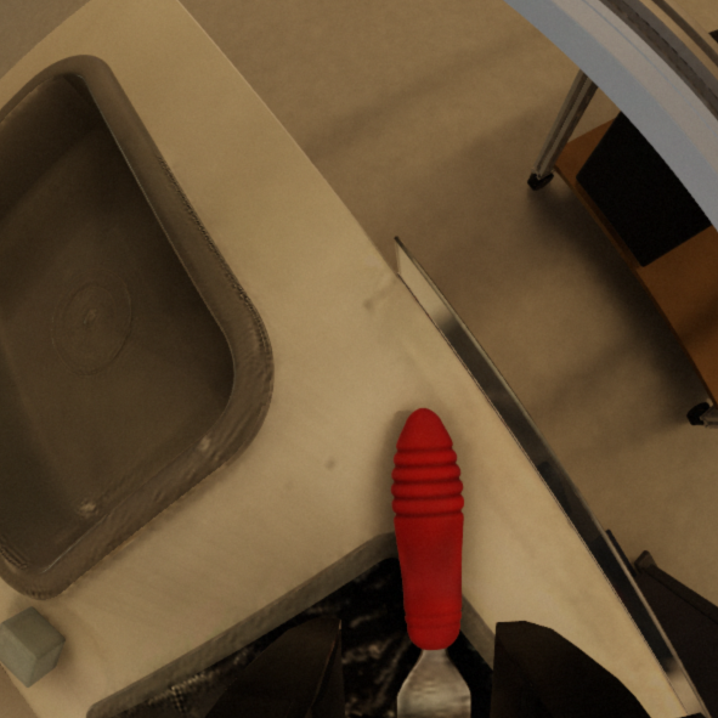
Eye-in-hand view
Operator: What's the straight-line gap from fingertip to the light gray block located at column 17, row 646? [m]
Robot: Roughly 0.179 m.
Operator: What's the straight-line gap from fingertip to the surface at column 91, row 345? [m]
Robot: Roughly 0.242 m.
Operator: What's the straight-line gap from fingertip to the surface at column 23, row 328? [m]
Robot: Roughly 0.296 m.
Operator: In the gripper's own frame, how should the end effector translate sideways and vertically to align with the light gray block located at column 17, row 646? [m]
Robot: 0.170 m left, 0.040 m down.
